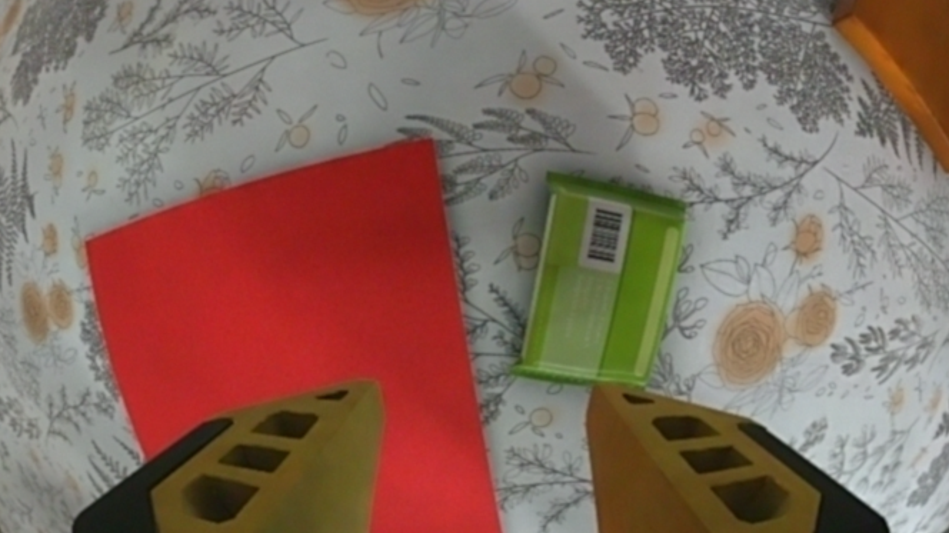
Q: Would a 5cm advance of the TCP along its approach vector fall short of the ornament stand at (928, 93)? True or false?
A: True.
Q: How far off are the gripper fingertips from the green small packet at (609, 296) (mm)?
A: Roughly 64mm.
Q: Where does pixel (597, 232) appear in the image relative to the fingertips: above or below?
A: Above.
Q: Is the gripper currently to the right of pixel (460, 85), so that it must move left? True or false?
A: True.
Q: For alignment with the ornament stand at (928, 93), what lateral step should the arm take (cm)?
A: Right by 22.9cm.
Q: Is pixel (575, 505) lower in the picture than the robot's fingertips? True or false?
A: True.
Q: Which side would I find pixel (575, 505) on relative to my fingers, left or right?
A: Right.
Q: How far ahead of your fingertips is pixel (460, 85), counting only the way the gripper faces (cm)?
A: Roughly 9.3cm.
